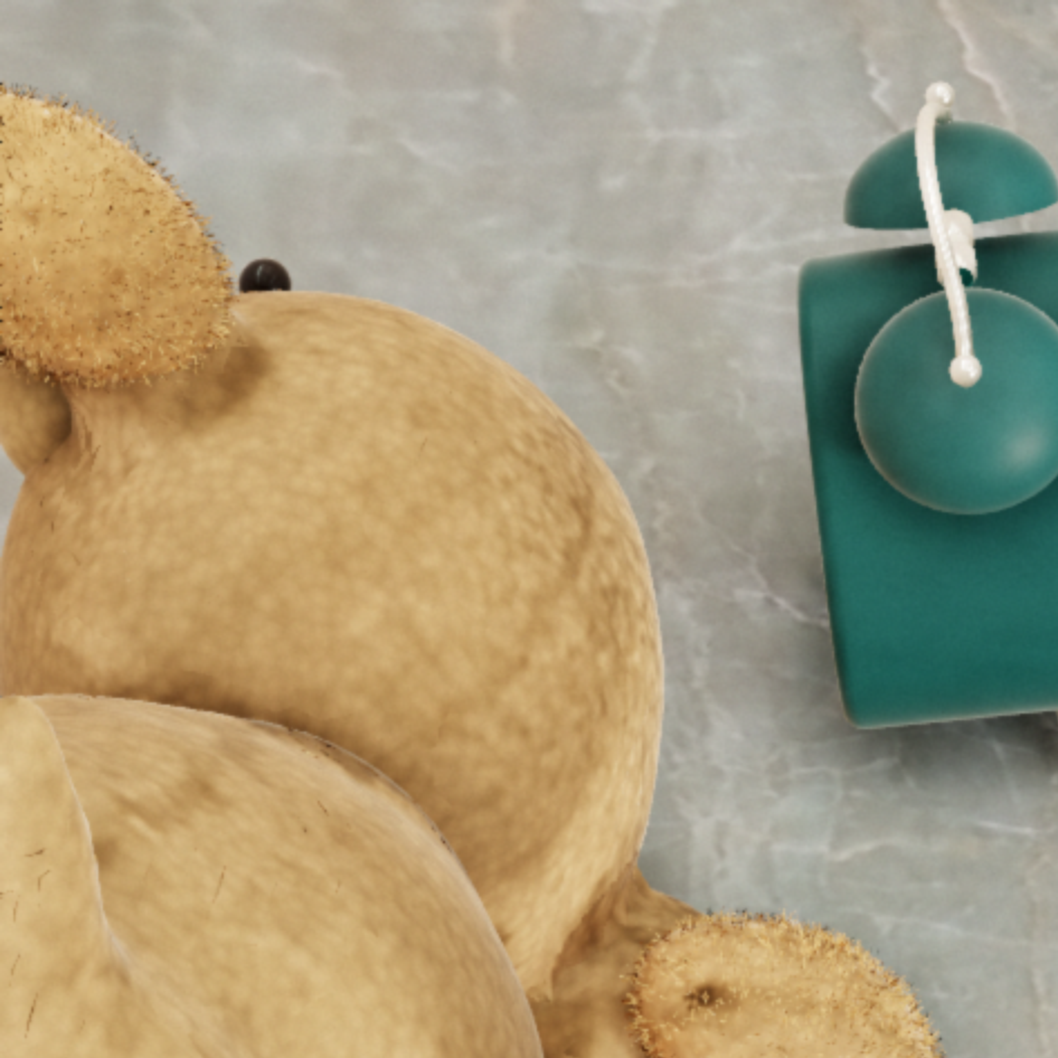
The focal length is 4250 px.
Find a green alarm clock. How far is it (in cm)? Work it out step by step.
Position in the image: (933, 446)
Endpoints: (936, 83), (999, 715)
Size in the image = sqrt((999 - 936)^2 + (715 - 83)^2) = 635 px
True size ≈ 10.7 cm
Depth = focal length * true size / size in the image = 4250 * 10.7 / 635 = 71.6 cm
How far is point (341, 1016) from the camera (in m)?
0.554
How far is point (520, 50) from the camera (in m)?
0.875
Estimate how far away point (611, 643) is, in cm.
65.9
